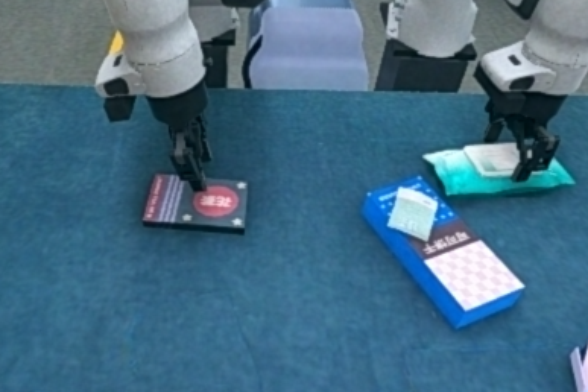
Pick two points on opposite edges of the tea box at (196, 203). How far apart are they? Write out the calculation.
Physical size ≈ 14.4 cm
Edge pixels: (149, 200), (246, 208)
Size in pixels = √((246 − 149)² + (208 − 200)²) = 97 px
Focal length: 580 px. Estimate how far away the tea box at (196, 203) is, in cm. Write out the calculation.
Depth = focal length × physical size / size in pixels = 580 × 14.4 / 97 = 86.1 cm
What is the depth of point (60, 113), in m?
1.029
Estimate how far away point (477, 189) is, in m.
0.892
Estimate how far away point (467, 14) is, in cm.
116.5
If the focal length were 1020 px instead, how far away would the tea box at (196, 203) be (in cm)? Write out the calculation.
Depth = focal length × physical size / size in pixels = 1020 × 14.4 / 97 = 151.4 cm
